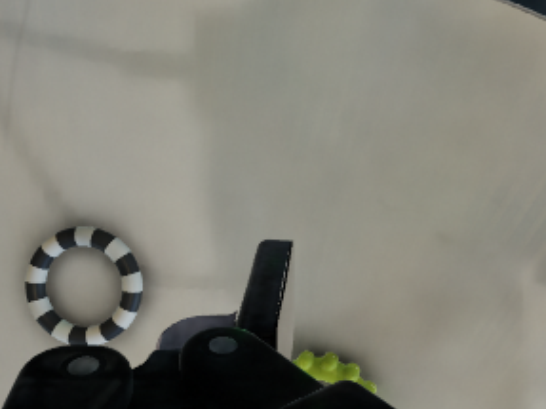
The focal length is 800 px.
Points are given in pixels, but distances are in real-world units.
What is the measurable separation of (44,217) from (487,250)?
22.6 cm

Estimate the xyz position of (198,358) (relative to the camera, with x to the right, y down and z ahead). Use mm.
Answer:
(-10, 21, 113)

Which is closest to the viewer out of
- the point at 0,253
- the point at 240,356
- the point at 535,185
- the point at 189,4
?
the point at 240,356

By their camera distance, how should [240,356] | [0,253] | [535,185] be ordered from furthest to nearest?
[0,253] → [535,185] → [240,356]

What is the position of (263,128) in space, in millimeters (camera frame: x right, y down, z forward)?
(-5, -38, 402)

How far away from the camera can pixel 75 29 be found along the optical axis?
418mm

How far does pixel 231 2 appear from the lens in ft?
1.317

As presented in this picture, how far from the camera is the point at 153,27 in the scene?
1.345ft

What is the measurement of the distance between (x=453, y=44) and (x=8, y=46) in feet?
0.744

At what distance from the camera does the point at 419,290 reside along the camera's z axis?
39.1cm

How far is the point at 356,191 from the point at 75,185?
14.5 centimetres

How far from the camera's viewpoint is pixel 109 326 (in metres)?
0.412

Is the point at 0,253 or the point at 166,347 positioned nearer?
the point at 166,347

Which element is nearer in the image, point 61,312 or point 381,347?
point 381,347

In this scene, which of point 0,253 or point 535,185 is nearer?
point 535,185

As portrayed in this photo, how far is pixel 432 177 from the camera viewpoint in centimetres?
38.7

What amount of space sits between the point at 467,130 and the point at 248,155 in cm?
10.9

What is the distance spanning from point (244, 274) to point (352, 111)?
0.098m

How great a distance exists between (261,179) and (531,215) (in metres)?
0.134

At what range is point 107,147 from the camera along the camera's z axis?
418 millimetres

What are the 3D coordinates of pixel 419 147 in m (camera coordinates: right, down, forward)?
(0.071, -0.028, 0.387)

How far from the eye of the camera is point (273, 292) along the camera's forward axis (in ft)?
0.442

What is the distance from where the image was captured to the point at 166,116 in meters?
0.411
